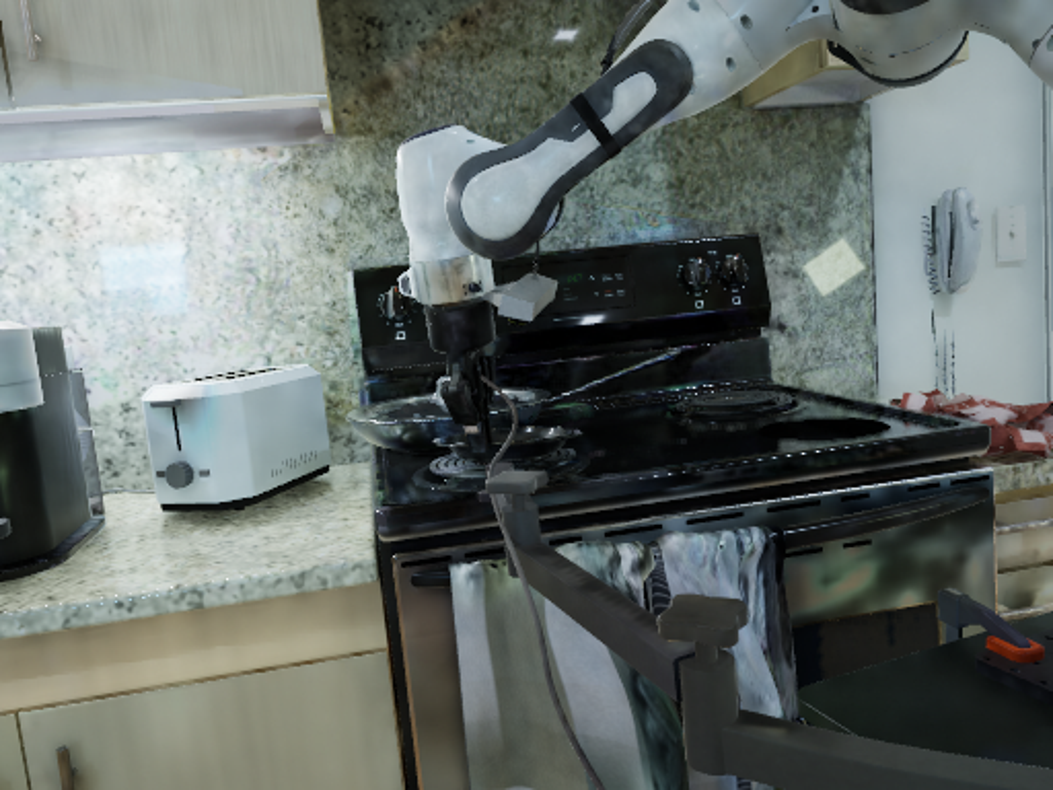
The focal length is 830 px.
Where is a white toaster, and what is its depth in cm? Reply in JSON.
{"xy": [237, 428], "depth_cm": 119.2}
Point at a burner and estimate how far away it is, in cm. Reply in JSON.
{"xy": [751, 396], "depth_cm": 133.1}
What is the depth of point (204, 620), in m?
0.94
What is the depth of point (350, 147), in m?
1.46
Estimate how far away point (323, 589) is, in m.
0.93
